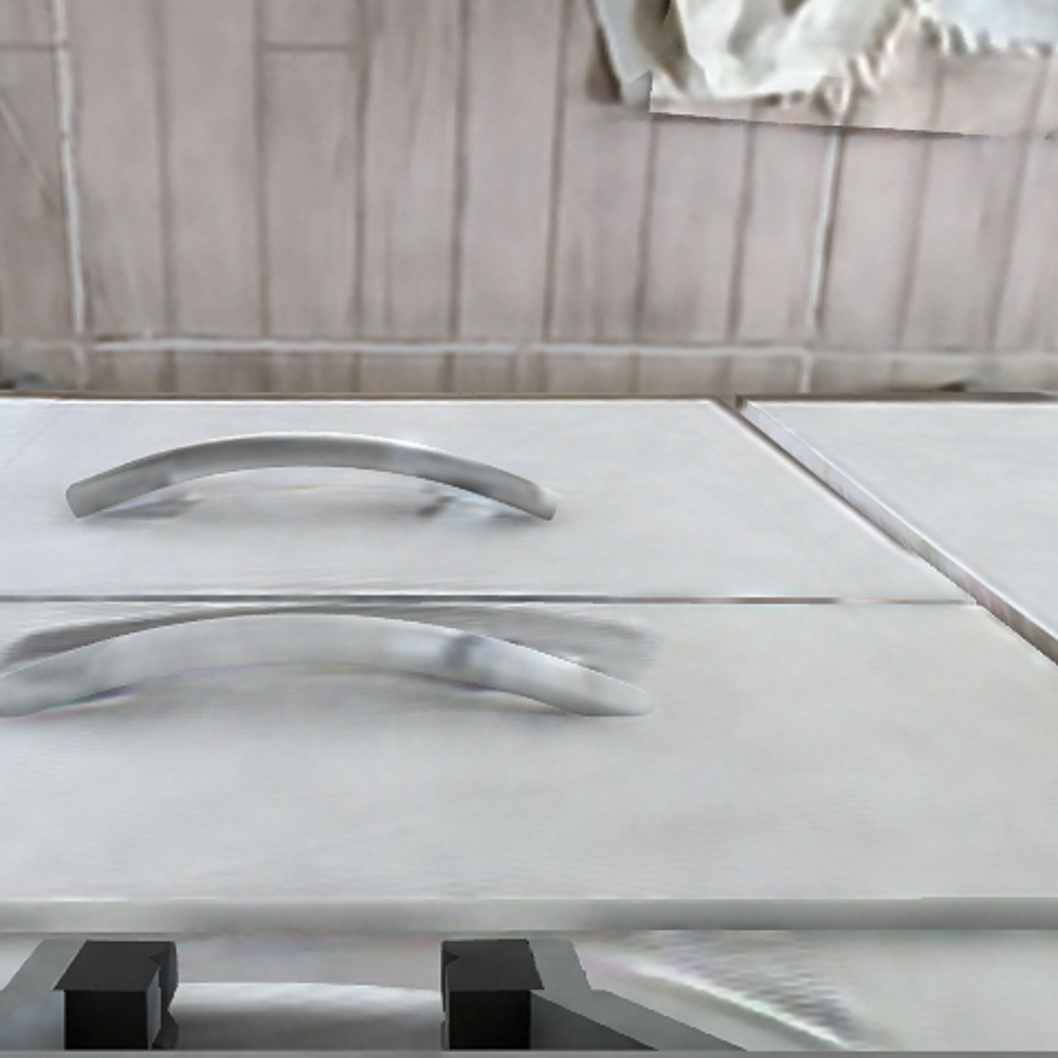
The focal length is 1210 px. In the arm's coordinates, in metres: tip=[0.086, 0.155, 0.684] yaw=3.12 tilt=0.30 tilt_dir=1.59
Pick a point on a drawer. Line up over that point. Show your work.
Drawer: pixel (294, 818)
Going straight down, the gripper lands at: (359, 290)
Offset right in the picture ~ -0.008 m
Offset up in the picture ~ -0.036 m
Picture right, in the arm's axes = (cos(yaw), sin(yaw)) = (cos(3.12), sin(3.12)) = (-1.000, 0.022)
Picture up, in the arm's axes = (-sin(yaw), cos(yaw)) = (-0.022, -1.000)
Move = offset right * picture right + offset up * picture up = -0.008 * (-1.000, 0.022) + (-0.036) * (-0.022, -1.000) = (0.009, 0.036) m
Goal = tip + move = (0.086, 0.155) + (0.009, 0.036) = (0.095, 0.191) m
Length of the move = sqrt(0.009**2 + 0.036**2) = 0.037 m
Lined up already (within 0.02 m)? 0.037 >= 0.02, so no
